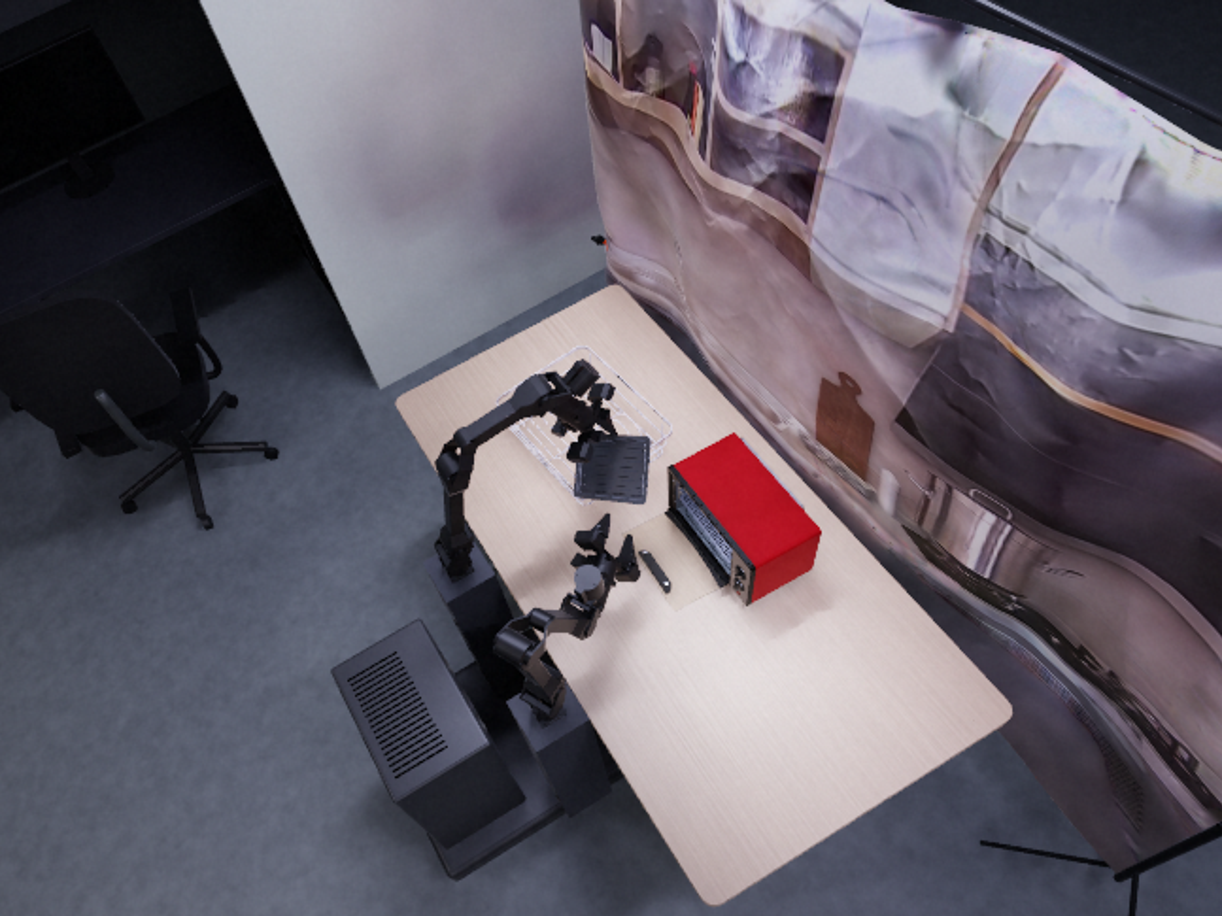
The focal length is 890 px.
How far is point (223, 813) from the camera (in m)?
2.79
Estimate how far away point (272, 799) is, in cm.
278.0
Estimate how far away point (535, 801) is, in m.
2.50
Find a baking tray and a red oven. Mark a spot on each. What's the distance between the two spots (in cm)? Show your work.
Baking tray: at (616, 461), depth ~ 202.3 cm
Red oven: at (729, 465), depth ~ 201.3 cm
Difference in the image plane ~ 25.6 cm
Depth difference = 202.3 - 201.3 = 1.0 cm
Distance = sqrt(difference in the image plane**2 + depth difference**2) = sqrt(25.6**2 + 1.0**2) = 25.6 cm
